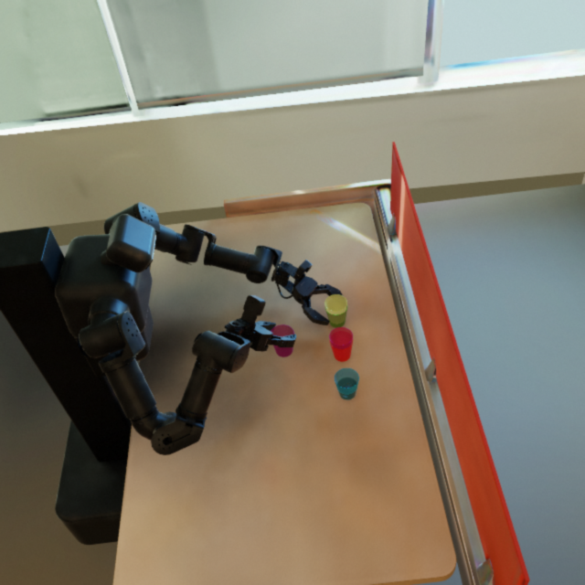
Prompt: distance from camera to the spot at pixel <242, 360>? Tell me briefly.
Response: 1.70 meters, roughly.

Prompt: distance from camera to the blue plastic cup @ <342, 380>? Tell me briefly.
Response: 2.03 meters, roughly.

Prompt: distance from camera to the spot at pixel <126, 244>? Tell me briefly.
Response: 1.66 meters, roughly.

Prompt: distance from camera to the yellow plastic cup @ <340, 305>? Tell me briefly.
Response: 2.23 meters, roughly.

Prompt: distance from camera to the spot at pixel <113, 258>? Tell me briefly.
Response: 1.67 meters, roughly.

